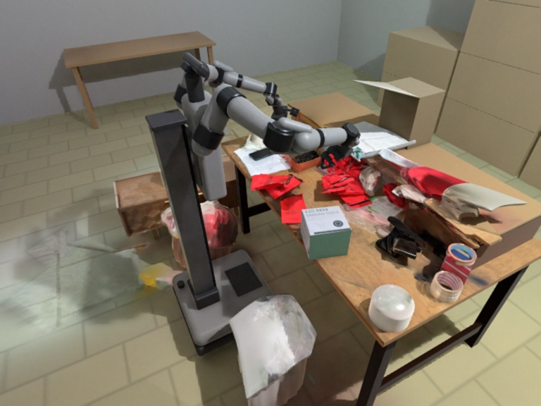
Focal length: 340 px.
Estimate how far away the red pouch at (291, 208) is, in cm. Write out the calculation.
True size ≈ 11.2 cm
Edges: (281, 209), (305, 207)
Size in pixels = √((305 − 281)² + (209 − 207)²) = 24 px
Depth = focal length × true size / size in pixels = 340 × 11.2 / 24 = 158.7 cm
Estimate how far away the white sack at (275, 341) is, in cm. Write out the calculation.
True size ≈ 46.4 cm
Edges: (265, 296), (288, 398)
Size in pixels = √((288 − 265)² + (398 − 296)²) = 105 px
Depth = focal length × true size / size in pixels = 340 × 46.4 / 105 = 150.2 cm
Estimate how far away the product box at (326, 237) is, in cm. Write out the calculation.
True size ≈ 19.9 cm
Edges: (323, 207), (328, 257)
Size in pixels = √((328 − 323)² + (257 − 207)²) = 50 px
Depth = focal length × true size / size in pixels = 340 × 19.9 / 50 = 135.3 cm
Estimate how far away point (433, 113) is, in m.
1.621
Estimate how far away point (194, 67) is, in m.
1.132
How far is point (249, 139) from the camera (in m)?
2.035
